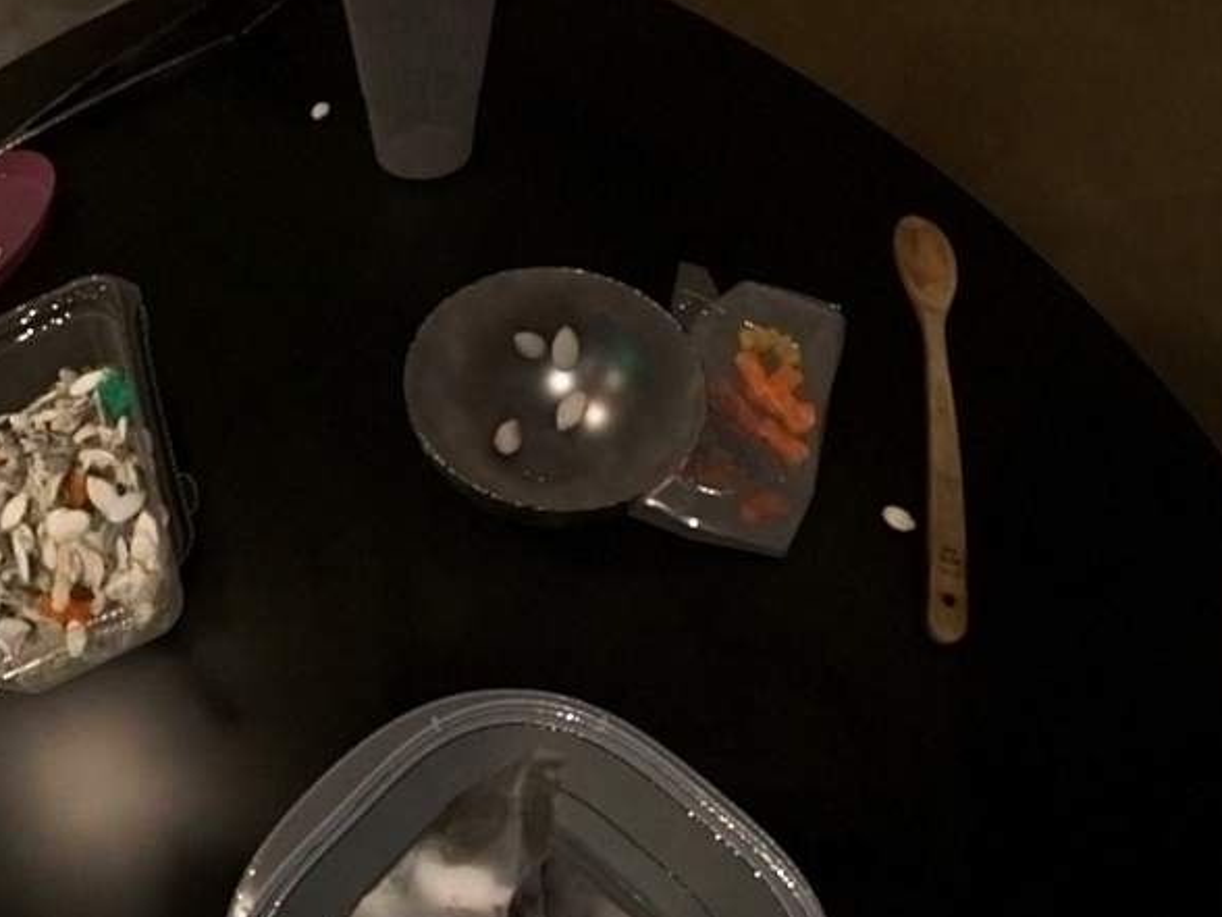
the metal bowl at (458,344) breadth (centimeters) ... 12.5
